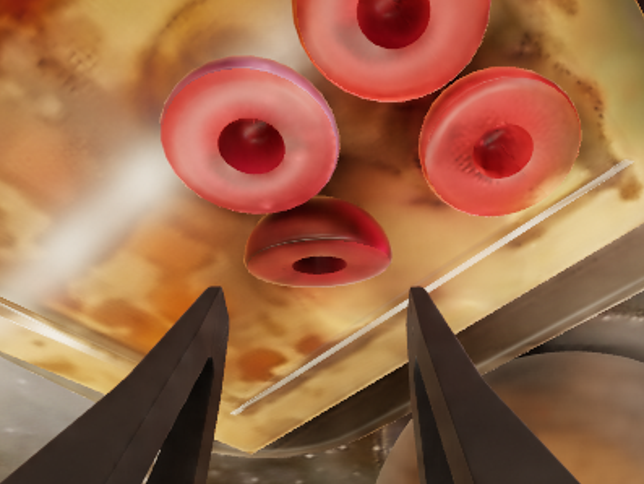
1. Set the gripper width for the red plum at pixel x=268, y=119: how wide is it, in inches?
I'd say 1.4 in.
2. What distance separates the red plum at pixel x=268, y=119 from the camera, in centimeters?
9.7 cm or so.
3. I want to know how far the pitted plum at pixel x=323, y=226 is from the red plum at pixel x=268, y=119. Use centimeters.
approx 2.6 cm
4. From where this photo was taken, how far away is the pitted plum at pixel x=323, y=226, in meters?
Estimated at 0.107 m.
